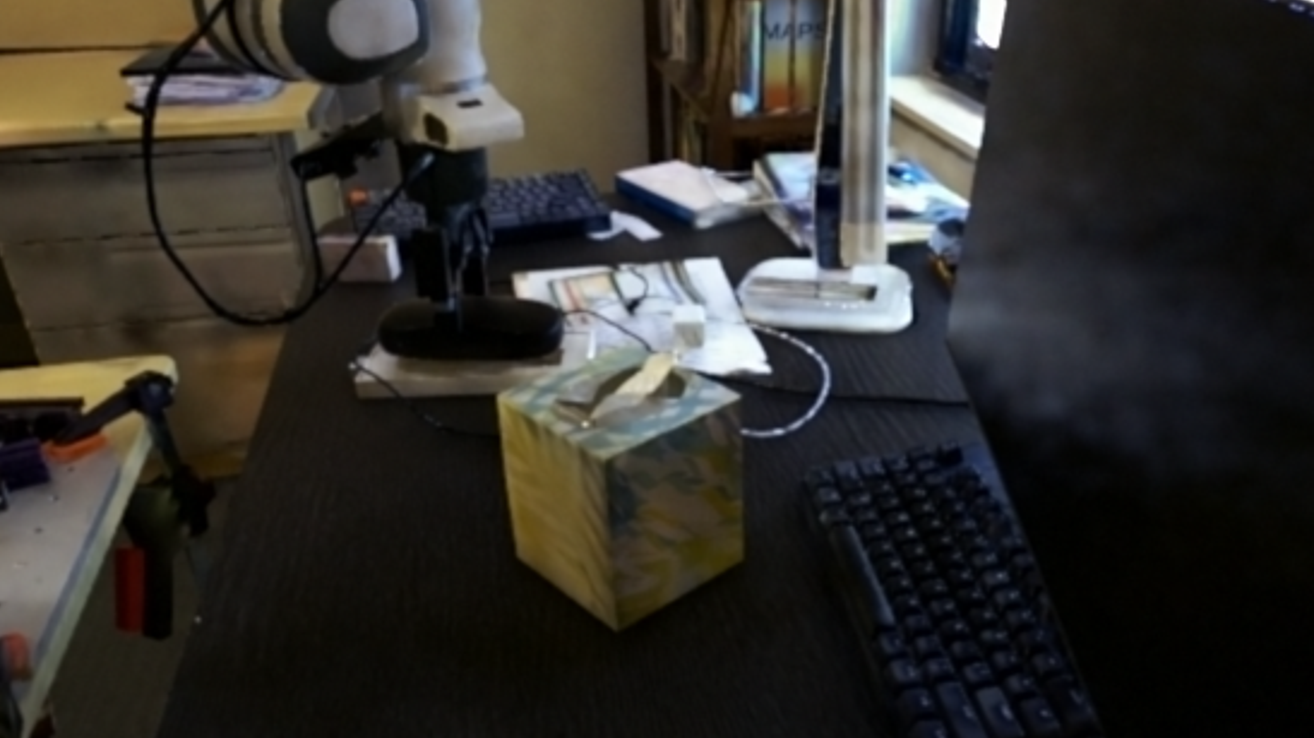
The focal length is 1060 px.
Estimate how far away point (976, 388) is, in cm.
72.5
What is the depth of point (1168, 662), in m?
0.41
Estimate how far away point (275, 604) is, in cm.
69.6
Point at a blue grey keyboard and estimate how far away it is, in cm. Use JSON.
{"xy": [527, 207], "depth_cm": 131.5}
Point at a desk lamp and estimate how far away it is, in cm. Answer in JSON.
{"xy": [849, 135], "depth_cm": 99.5}
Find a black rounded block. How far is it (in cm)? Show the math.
Pixel: (484, 337)
Opposite edges: (377, 328), (563, 328)
Size in pixels = 563 - 377 = 186 px
Physical size: about 16.8 cm
Depth = focal length * physical size / size in pixels = 1060 * 16.8 / 186 = 95.7 cm
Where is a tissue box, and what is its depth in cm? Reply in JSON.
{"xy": [606, 441], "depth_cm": 62.7}
